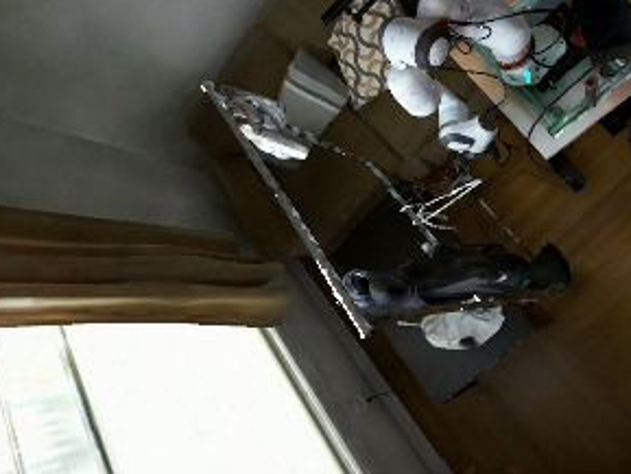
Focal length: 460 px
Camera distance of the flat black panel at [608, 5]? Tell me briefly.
It's 1.32 meters away.

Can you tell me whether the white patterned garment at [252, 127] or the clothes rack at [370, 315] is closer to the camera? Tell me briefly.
The clothes rack, by the look of it.

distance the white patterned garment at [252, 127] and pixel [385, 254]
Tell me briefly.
~1.16 meters

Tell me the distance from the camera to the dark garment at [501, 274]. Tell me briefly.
Estimated at 0.92 meters.

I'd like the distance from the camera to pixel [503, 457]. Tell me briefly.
It's roughly 2.19 meters from the lens.

